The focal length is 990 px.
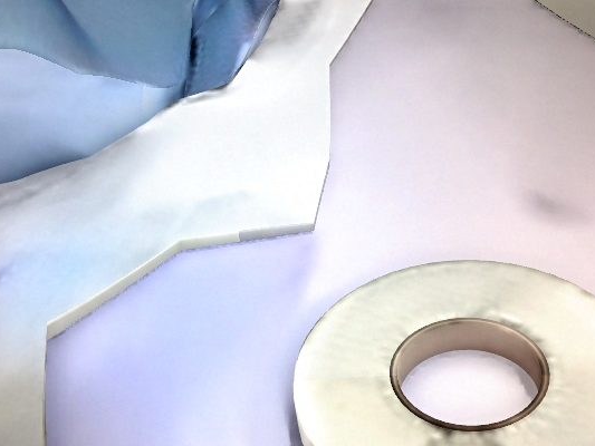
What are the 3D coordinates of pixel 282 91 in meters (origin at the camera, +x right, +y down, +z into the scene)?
(-0.006, -0.052, 0.393)

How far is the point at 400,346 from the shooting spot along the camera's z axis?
0.881ft

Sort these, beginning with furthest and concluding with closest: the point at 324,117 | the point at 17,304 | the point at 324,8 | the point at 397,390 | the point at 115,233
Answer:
the point at 324,8 → the point at 324,117 → the point at 115,233 → the point at 17,304 → the point at 397,390

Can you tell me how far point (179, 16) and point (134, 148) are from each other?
0.08 metres

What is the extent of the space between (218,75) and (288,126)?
5.7 centimetres

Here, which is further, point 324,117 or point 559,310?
point 324,117

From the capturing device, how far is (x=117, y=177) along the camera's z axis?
35.3cm

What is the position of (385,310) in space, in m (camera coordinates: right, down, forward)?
(0.025, 0.025, 0.280)

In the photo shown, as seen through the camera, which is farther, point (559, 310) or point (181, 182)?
point (181, 182)

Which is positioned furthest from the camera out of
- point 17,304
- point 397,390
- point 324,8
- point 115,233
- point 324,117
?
point 324,8

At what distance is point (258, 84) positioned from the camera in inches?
15.78

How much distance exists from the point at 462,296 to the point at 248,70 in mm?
169

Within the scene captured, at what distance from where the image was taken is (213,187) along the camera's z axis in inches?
13.55

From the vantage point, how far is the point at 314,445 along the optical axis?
0.24 m

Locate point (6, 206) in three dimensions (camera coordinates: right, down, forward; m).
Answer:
(-0.101, -0.006, 0.341)

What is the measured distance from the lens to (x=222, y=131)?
0.37 metres

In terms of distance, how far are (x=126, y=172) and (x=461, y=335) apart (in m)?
0.14

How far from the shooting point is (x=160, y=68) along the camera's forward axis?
39.1 centimetres

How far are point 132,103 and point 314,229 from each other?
0.303 ft

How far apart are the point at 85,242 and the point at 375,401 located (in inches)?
4.87

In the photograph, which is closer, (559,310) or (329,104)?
(559,310)

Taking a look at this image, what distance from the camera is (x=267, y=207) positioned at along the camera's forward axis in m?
0.34

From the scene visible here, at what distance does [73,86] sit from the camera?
0.35 meters
